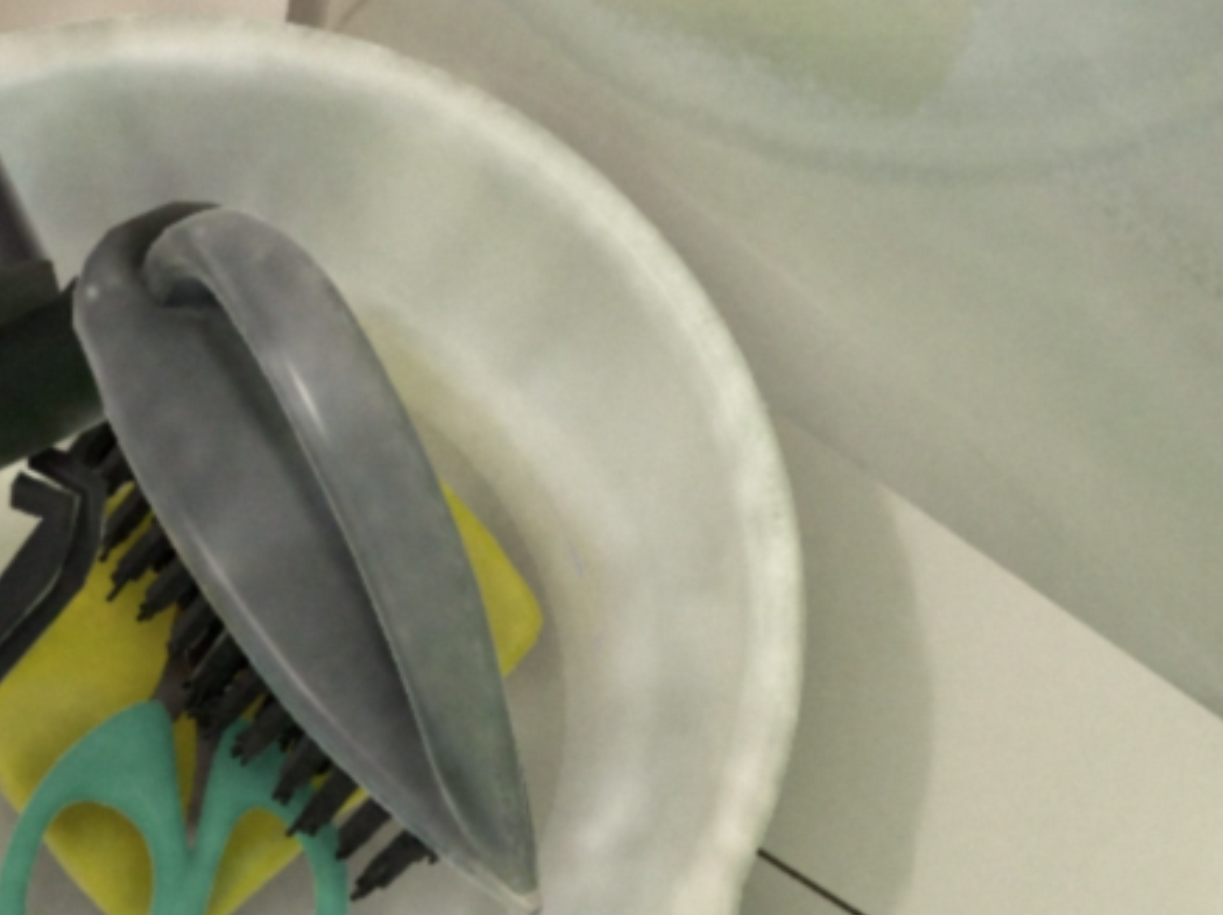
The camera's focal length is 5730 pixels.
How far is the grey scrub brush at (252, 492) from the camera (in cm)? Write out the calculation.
Real span ≈ 12.2 cm
Edges: (135, 218), (411, 862)
Span in the image = √((411 − 135)² + (862 − 218)²) = 701 px
Distance from the camera = focal length × real span / span in the image = 5730 × 12.2 / 701 = 99.7 cm
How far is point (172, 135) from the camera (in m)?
1.01
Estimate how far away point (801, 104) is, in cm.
93.2
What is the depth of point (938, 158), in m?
0.92
